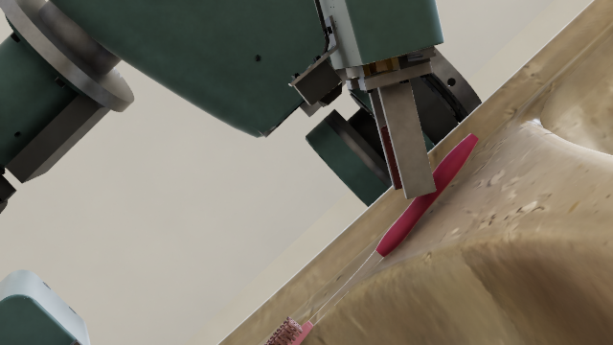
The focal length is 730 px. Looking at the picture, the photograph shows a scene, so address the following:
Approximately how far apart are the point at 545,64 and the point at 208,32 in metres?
0.311

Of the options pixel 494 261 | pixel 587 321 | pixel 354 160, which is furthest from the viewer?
pixel 354 160

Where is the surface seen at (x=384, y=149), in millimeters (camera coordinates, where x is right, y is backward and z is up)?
(49, -456, 15)

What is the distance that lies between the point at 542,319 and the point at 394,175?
13.7cm

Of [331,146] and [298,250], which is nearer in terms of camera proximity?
[331,146]

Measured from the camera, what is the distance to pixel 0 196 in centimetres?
75.3

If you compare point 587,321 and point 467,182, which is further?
point 467,182

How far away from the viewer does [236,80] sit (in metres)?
0.675

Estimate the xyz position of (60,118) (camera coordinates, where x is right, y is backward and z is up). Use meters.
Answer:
(-0.240, -0.714, 0.053)

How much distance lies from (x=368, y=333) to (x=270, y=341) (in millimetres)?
60

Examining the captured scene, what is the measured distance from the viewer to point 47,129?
2.347ft

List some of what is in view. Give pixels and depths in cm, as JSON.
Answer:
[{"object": "pink toothbrush", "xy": [295, 331], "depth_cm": 44.6}]

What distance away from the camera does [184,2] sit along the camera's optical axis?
25.91 inches

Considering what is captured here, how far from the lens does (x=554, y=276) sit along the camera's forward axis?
32.5cm

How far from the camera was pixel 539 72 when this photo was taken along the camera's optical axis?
484 millimetres

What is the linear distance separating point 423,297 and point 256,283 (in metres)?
1.182

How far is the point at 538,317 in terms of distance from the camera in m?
0.354

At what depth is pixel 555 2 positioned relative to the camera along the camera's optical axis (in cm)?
150.5
